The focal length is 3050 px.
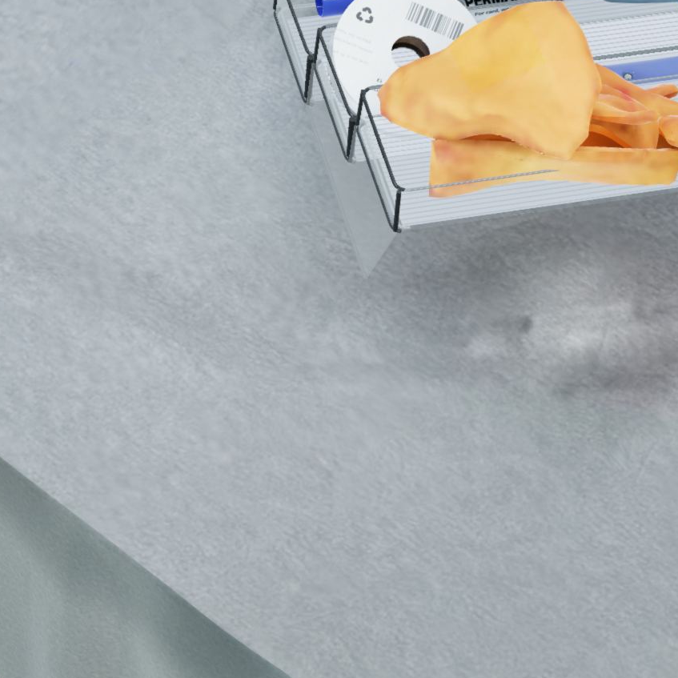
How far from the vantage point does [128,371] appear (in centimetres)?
154.4

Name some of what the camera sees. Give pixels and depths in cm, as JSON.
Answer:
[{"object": "orange cloth", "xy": [529, 70], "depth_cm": 150.8}]

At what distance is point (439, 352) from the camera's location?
1570mm

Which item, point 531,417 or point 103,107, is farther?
point 103,107

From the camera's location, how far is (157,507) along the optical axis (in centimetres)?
149.3

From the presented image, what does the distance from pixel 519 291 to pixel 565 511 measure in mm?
142

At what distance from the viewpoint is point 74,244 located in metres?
1.593

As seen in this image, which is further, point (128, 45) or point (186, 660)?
point (128, 45)

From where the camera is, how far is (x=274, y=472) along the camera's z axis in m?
1.513

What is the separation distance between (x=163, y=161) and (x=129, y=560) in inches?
10.16

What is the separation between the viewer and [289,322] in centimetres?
157.4

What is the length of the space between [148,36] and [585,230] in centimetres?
26.9

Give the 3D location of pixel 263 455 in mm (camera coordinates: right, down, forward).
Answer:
(-38, 58, 1518)

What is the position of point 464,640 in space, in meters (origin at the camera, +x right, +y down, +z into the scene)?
(0.060, 0.145, 1.460)

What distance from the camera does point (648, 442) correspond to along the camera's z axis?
1545 mm

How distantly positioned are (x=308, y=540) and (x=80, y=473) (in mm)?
118

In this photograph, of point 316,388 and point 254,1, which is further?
point 254,1

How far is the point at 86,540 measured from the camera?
1.494 m
